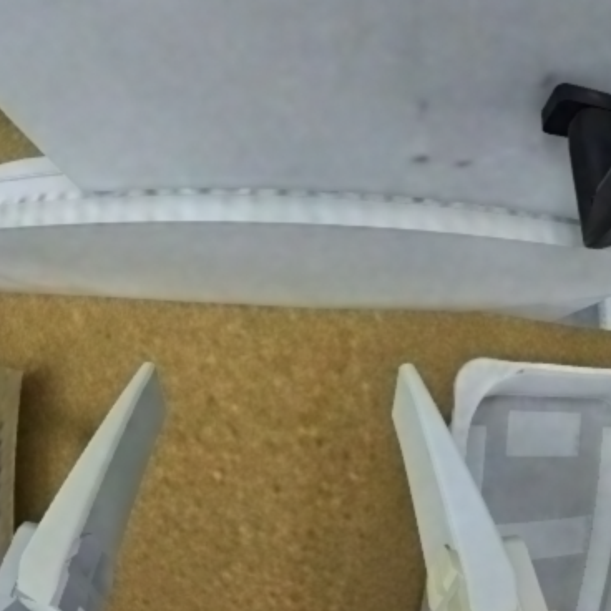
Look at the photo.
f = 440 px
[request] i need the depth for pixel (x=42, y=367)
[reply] 47.9 cm
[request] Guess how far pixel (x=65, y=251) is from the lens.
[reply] 31.1 cm
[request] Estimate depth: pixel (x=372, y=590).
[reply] 39.7 cm
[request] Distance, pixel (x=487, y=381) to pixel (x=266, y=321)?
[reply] 23.9 cm
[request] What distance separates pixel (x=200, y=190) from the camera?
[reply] 25.0 cm
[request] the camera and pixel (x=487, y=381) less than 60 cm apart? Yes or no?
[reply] yes
